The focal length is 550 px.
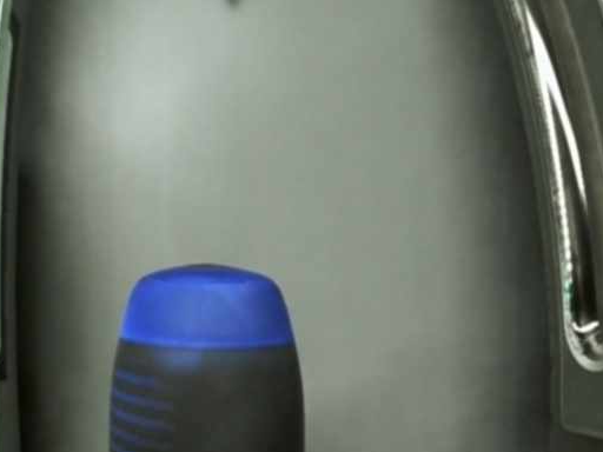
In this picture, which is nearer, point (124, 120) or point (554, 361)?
point (554, 361)

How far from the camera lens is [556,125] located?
17.4cm

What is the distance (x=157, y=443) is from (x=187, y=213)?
16.2 cm

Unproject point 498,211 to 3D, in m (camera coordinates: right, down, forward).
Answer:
(0.101, -0.009, 0.269)

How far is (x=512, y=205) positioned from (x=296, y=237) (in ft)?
0.383

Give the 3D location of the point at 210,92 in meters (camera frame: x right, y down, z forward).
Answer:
(-0.041, -0.064, 0.251)

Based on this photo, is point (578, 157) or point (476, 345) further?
point (476, 345)

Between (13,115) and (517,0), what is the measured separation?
0.215 metres

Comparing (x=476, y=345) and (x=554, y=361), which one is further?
(x=476, y=345)

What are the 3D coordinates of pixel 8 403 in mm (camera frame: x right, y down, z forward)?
(-120, 73, 195)

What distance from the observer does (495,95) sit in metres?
0.283

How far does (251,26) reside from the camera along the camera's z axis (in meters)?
0.262

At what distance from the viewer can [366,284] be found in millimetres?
248

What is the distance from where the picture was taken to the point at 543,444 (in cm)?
25.2

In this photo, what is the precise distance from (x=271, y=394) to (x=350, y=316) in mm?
156

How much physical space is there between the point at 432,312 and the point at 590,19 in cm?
15.1

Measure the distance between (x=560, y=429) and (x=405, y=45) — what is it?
198mm

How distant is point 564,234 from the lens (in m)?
0.167

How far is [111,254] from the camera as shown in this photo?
0.747 ft

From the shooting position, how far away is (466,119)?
276mm

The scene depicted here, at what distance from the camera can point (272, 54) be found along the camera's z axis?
26.1 cm
